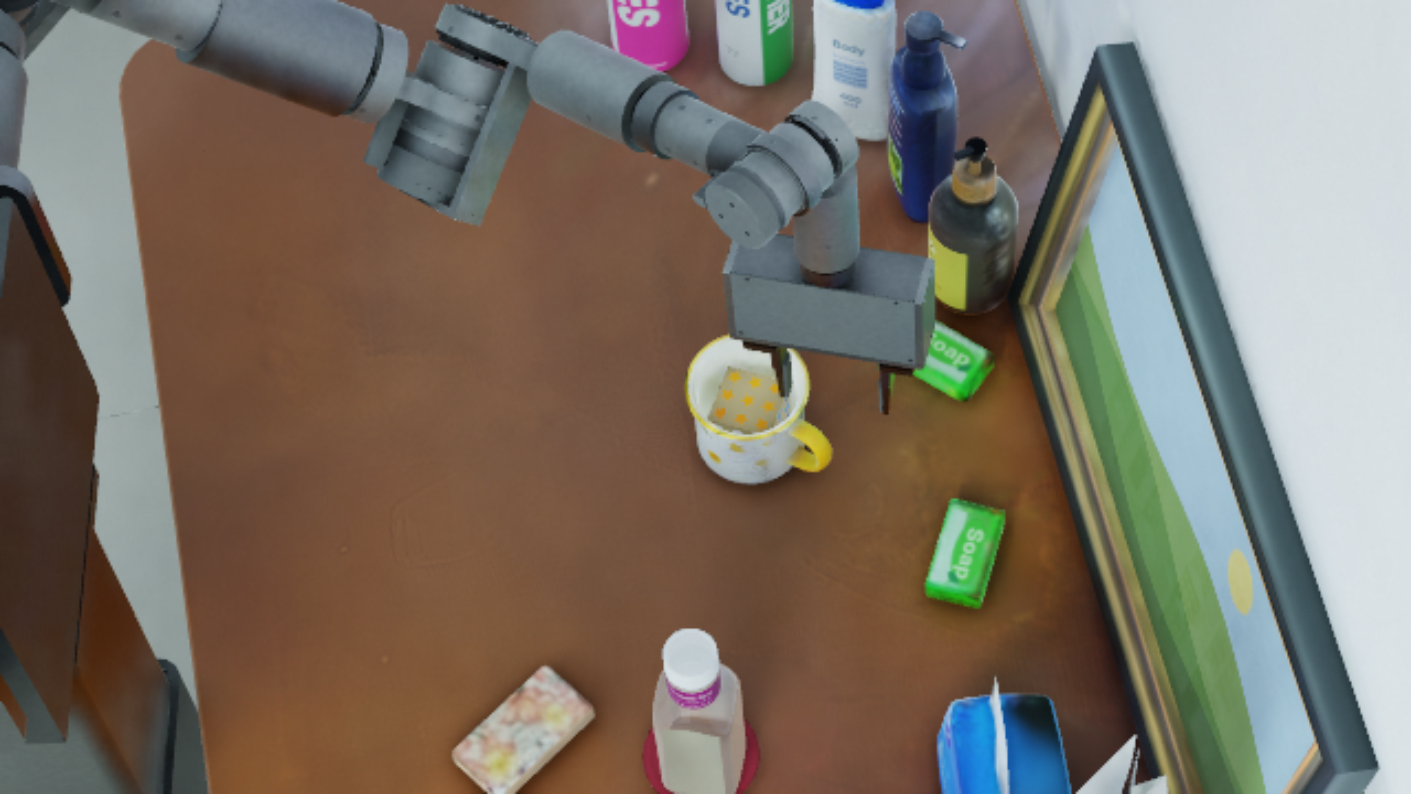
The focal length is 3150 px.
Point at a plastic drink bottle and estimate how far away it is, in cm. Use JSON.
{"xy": [715, 748], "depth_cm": 232.9}
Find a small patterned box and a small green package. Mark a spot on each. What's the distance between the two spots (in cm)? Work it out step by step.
Small patterned box: at (501, 746), depth ≈ 243.4 cm
Small green package: at (953, 552), depth ≈ 249.5 cm
Difference across the image ≈ 38.3 cm
Depth difference = 249.5 - 243.4 = 6.1 cm
Total distance = √(difference across the image² + depth difference²) = √(38.3² + 6.1²) = 38.8 cm
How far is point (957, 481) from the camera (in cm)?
255.1
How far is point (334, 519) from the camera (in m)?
2.563
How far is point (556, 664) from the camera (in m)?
2.488
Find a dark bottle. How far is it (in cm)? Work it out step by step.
Pixel: (962, 267)
Edge pixels: (928, 244), (1016, 244)
Apparent size = 1016 - 928 = 88 px
Actual size ≈ 7.1 cm
Distance = focal length × actual size / apparent size = 3150 × 7.1 / 88 = 254.1 cm
